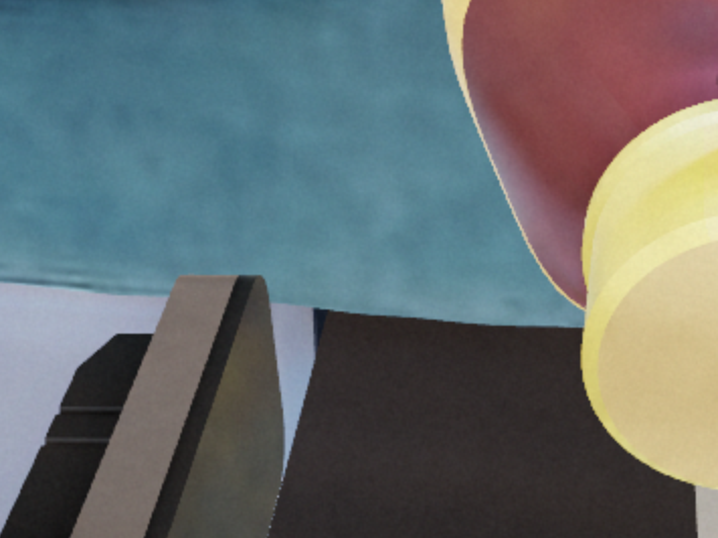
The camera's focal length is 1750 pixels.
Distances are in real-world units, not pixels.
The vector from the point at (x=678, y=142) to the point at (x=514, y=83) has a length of 29 mm.
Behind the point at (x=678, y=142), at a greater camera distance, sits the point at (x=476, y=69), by 33 mm.
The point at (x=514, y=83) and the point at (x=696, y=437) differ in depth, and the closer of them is the point at (x=696, y=437).
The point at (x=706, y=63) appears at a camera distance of 168 mm.
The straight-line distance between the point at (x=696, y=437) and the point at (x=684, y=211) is 22 mm.
